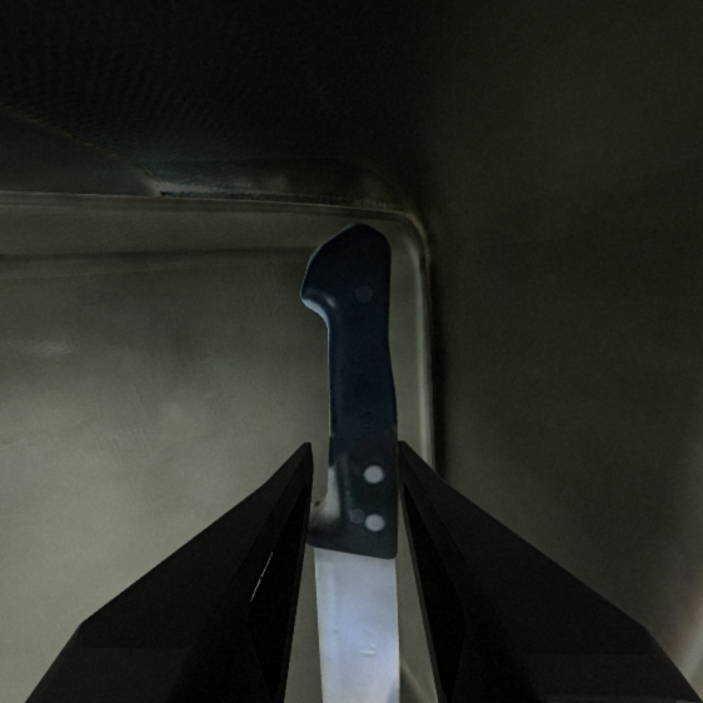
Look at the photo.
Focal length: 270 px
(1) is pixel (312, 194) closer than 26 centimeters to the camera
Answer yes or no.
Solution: yes
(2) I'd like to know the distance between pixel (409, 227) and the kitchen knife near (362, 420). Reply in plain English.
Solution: The vector from pixel (409, 227) to the kitchen knife near (362, 420) has a length of 9.6 centimeters.
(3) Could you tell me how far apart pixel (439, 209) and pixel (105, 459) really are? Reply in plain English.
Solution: The real-world distance between pixel (439, 209) and pixel (105, 459) is approximately 18.0 centimeters.
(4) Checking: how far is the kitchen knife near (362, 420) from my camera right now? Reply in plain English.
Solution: From where the picture was taken, the kitchen knife near (362, 420) is about 10.3 centimeters away.
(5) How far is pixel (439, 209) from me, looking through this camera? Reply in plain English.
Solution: Seen from the camera, pixel (439, 209) lies at a depth of 12.1 centimeters.
